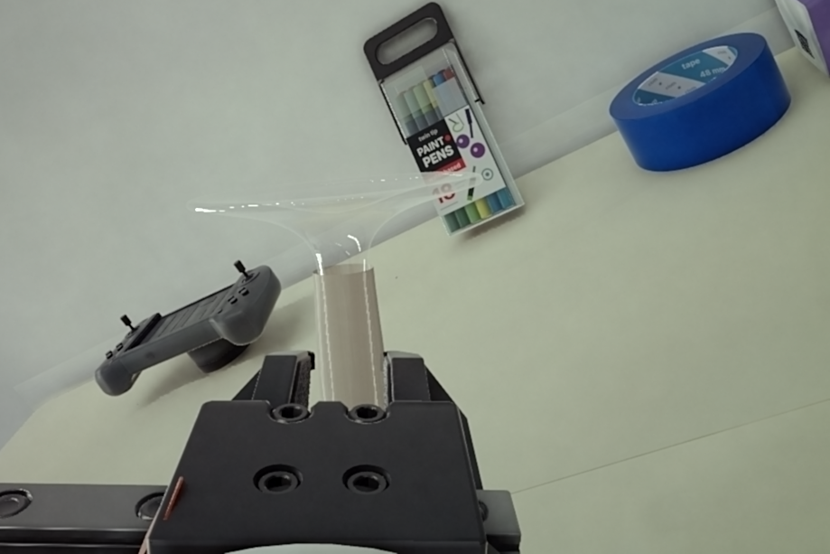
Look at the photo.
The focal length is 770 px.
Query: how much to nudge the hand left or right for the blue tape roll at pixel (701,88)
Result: Looks like 23.9 cm right.
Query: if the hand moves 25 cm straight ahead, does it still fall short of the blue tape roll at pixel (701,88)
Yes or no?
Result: yes
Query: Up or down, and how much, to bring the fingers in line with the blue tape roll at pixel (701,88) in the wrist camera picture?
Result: Estimate: 1.8 cm up.
